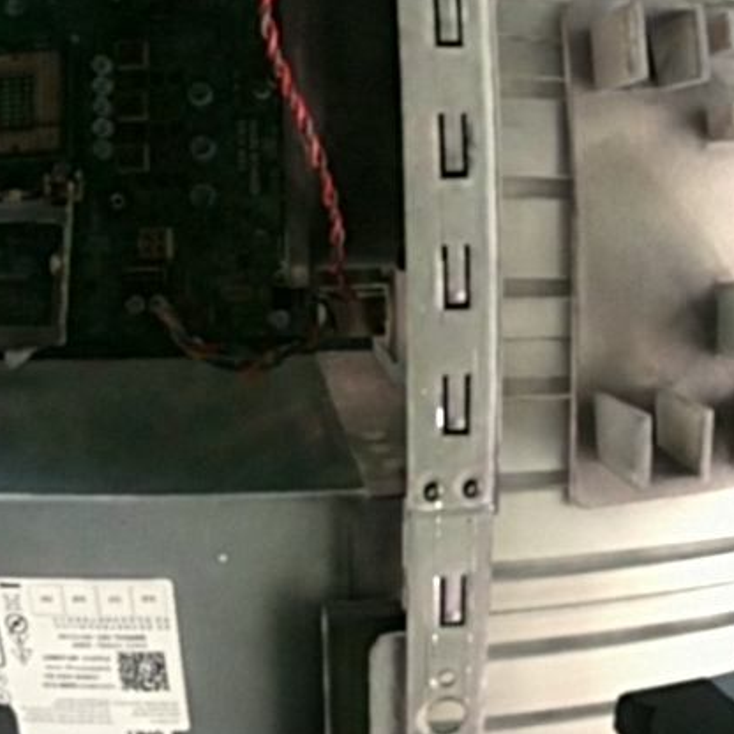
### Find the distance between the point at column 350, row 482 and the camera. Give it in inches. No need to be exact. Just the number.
6

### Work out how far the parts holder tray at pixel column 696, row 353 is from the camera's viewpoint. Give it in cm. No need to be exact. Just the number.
33

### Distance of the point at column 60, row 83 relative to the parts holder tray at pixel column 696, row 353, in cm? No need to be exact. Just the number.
27

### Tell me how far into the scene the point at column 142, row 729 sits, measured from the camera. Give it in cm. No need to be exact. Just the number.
16

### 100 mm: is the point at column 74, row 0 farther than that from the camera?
yes

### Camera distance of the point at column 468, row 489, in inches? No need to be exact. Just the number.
6

